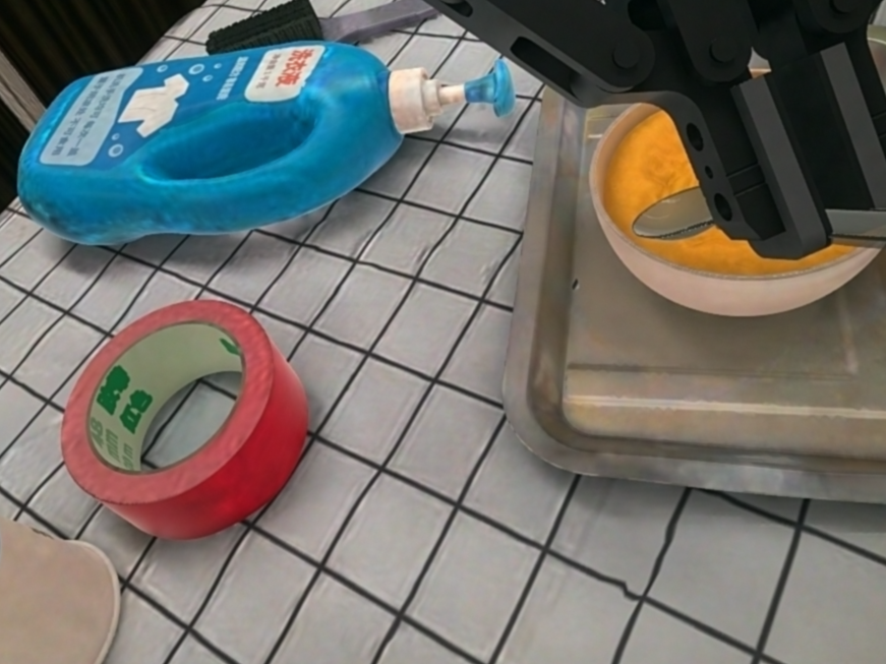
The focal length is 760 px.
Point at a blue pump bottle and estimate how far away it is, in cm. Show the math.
Location: (274, 164)
Endpoints: (18, 173), (515, 100)
Apparent size = sqrt((515 - 18)**2 + (173 - 100)**2) = 502 px
Actual size ~ 28.0 cm
Distance from the camera = focal length * actual size / apparent size = 760 * 28.0 / 502 = 42.4 cm
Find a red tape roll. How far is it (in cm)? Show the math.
Location: (94, 451)
Endpoints: (87, 493), (281, 354)
Apparent size = sqrt((281 - 87)**2 + (493 - 354)**2) = 239 px
Actual size ~ 9.5 cm
Distance from the camera = focal length * actual size / apparent size = 760 * 9.5 / 239 = 30.2 cm
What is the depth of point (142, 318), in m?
0.357
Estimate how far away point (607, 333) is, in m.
0.329
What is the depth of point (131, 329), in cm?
35.4
